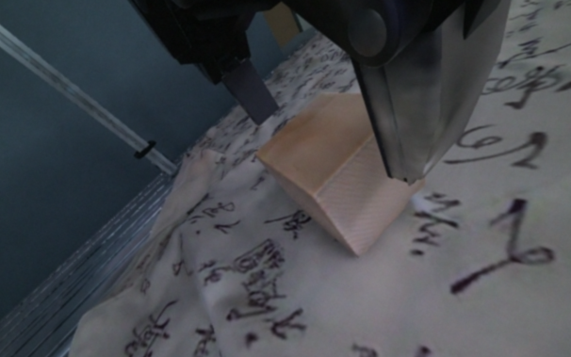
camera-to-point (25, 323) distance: 28.9 centimetres.
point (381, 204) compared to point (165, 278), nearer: Point (381, 204).
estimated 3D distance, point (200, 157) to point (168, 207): 8.7 centimetres.
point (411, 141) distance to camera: 3.7 centimetres.
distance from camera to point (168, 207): 25.8 centimetres.
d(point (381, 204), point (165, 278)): 17.7 centimetres.
